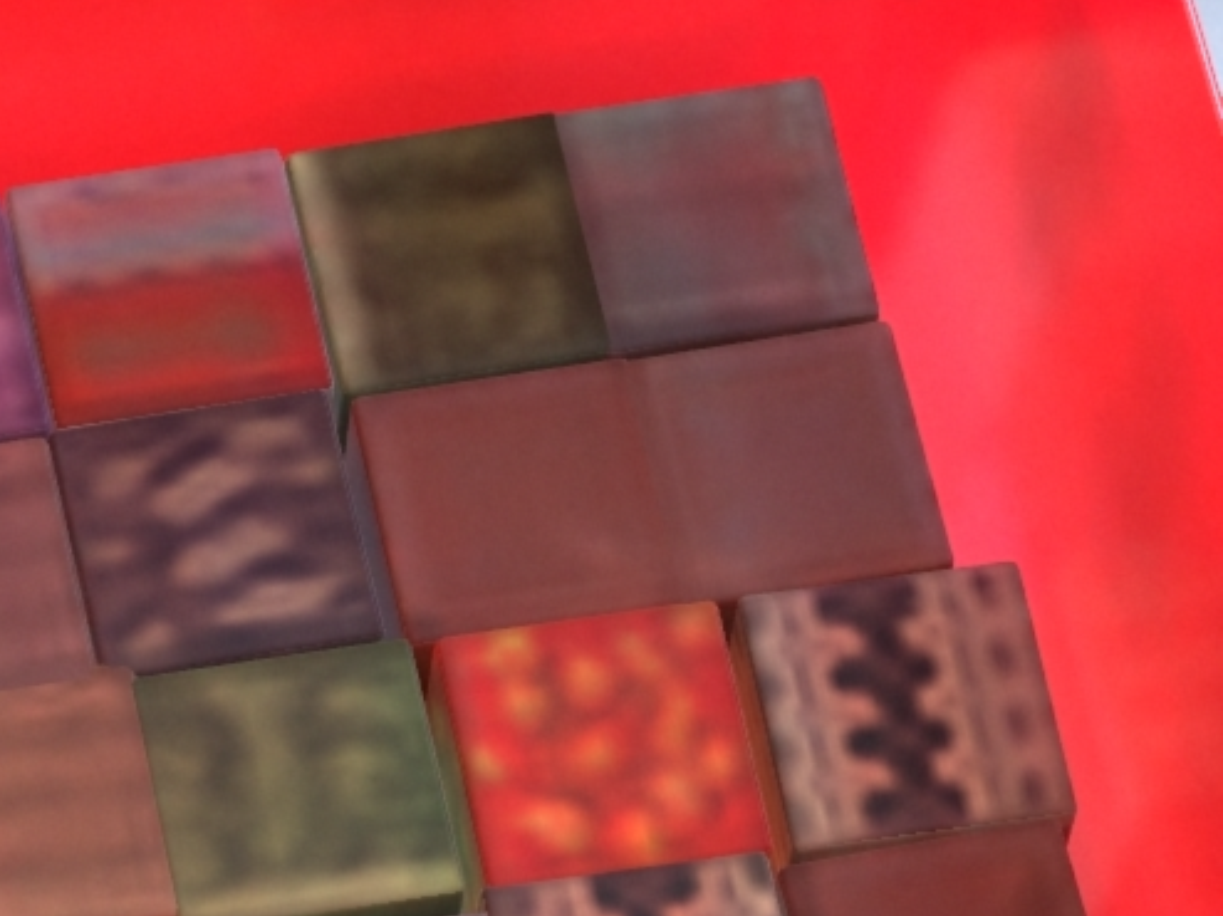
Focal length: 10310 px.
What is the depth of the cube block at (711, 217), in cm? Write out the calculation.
True span ≈ 1.9 cm
Opposite edges: (584, 238), (851, 196)
Span in the image = √((851 - 584)² + (238 - 196)²) = 270 px
Distance = focal length × true span / span in the image = 10310 × 1.9 / 270 = 72.6 cm
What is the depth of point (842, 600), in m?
0.718
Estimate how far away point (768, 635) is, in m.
0.717
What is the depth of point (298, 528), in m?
0.720
